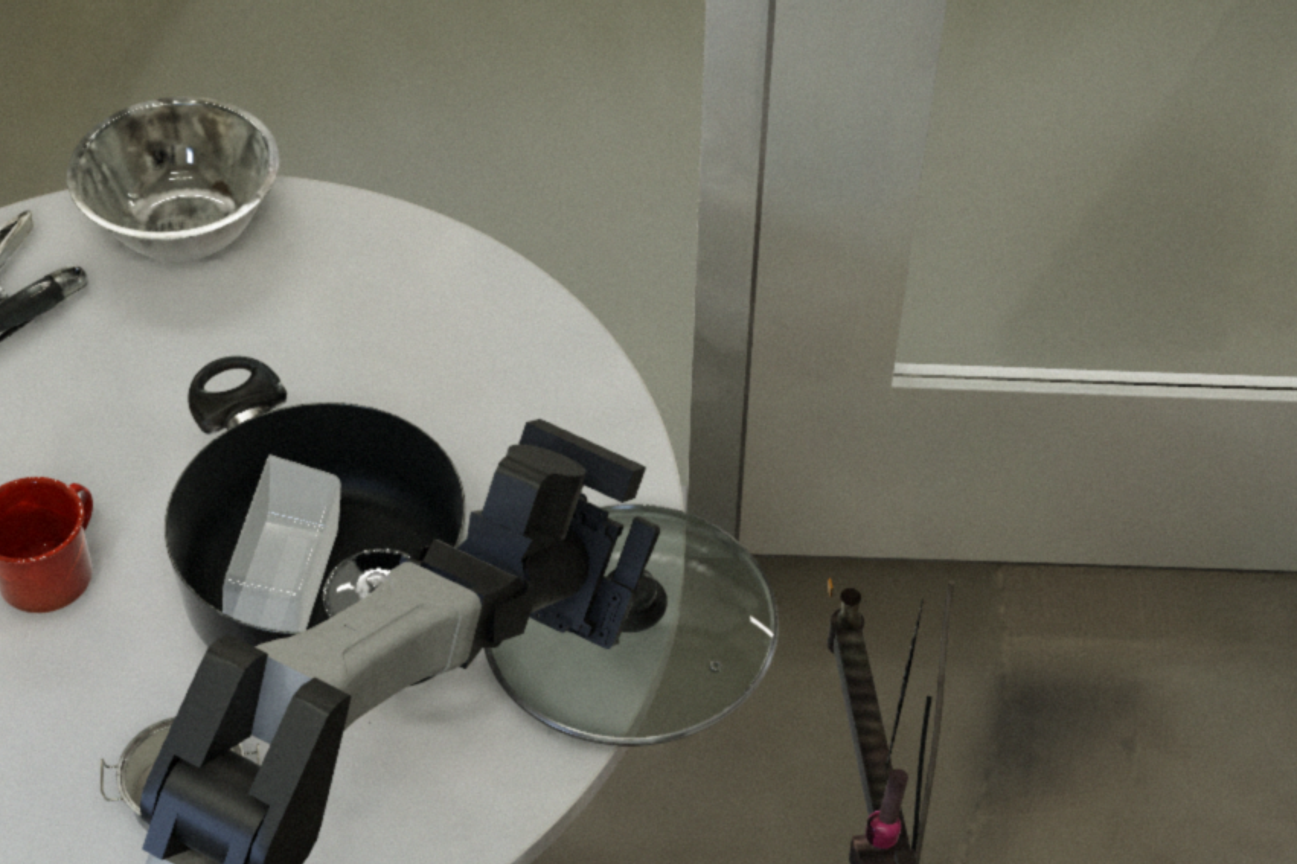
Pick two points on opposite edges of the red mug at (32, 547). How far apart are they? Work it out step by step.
True span ≈ 11.3 cm
Edges: (32, 477), (32, 612)
Apparent span = 612 - 477 = 135 px
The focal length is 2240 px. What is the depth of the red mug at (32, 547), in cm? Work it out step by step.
Distance = focal length · true span / apparent span = 2240 · 11.3 / 135 = 187.5 cm
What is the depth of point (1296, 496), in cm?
270.2
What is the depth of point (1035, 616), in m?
2.787
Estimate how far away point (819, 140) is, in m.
2.301
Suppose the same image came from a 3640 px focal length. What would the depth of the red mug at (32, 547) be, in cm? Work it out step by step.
Distance = focal length · true span / apparent span = 3640 · 11.3 / 135 = 304.7 cm
